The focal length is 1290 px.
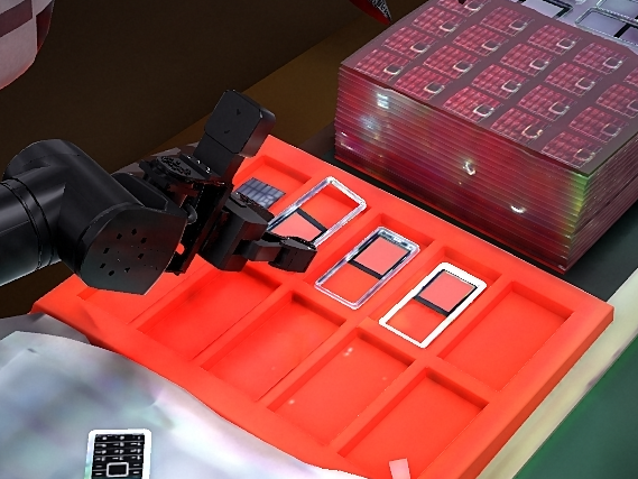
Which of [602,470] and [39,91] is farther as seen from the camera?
[39,91]

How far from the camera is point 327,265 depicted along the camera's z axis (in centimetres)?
139.0

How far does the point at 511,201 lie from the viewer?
1.417 m

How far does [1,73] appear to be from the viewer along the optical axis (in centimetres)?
117.1

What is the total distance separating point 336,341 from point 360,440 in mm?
120

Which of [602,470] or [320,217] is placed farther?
[320,217]

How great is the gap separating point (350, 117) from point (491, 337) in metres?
0.337

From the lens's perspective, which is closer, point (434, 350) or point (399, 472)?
point (399, 472)

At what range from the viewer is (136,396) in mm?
1221

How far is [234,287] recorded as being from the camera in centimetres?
136.7

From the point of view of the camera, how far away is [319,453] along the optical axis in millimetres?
1180

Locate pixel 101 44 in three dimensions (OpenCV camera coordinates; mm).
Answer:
(-531, -476, 3136)

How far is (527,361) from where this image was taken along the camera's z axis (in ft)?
4.277

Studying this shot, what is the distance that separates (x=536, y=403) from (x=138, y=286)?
1.432ft

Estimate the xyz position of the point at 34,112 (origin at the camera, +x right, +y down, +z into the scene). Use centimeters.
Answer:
(-64.6, -28.7, 291.1)

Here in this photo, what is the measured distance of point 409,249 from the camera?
142.0cm

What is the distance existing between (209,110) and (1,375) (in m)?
1.762
